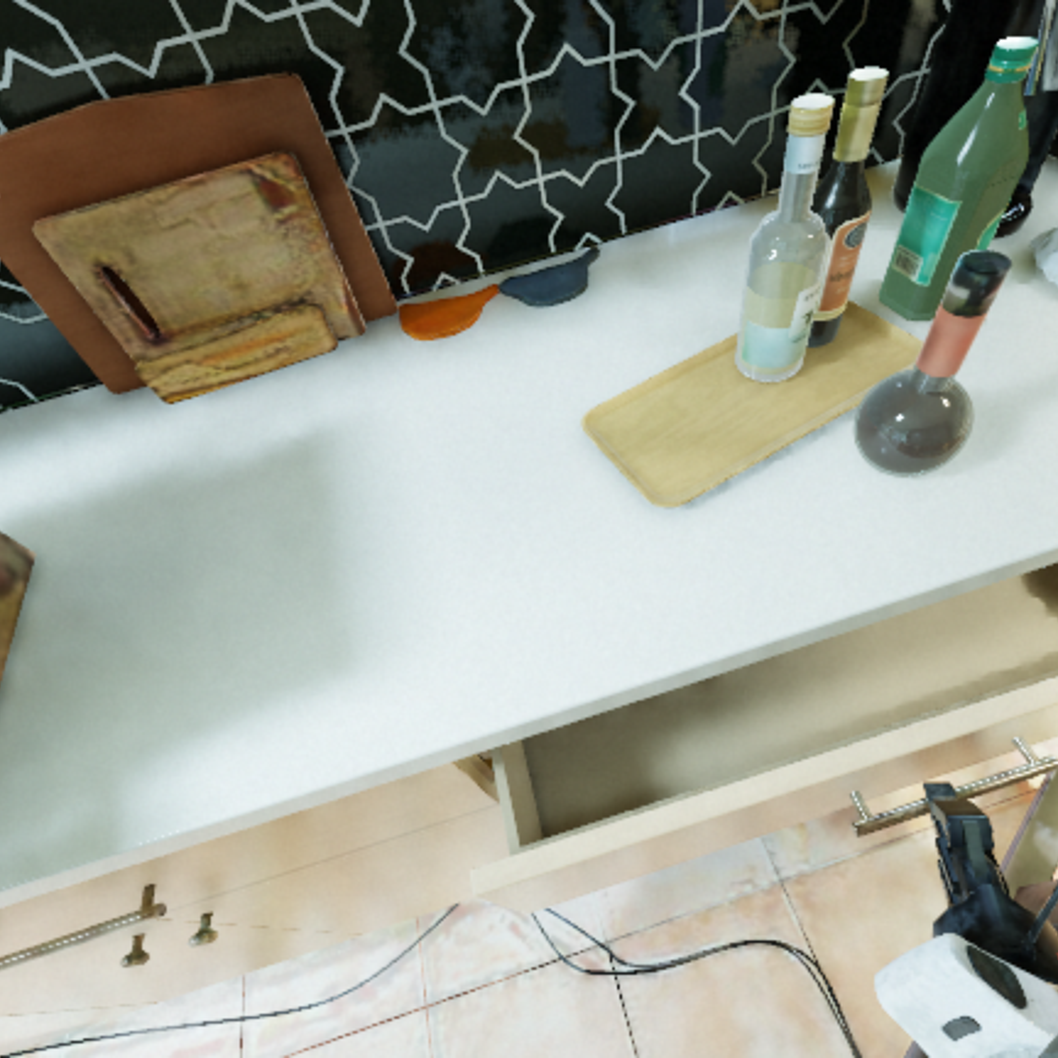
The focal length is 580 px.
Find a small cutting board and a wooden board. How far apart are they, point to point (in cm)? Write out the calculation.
Small cutting board: pixel (280, 336), depth ≈ 74.2 cm
Wooden board: pixel (253, 224), depth ≈ 66.3 cm
Difference in the image plane ≈ 10.3 cm
Depth difference = 74.2 - 66.3 = 7.9 cm
Distance = √(difference in the image plane² + depth difference²) = √(10.3² + 7.9²) = 13.0 cm
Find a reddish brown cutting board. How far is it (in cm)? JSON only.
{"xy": [30, 155], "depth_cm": 58.4}
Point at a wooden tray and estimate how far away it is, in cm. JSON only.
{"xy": [672, 429], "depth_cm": 60.0}
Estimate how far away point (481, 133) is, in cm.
70.4
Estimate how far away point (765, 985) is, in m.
1.05
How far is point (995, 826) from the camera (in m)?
1.15
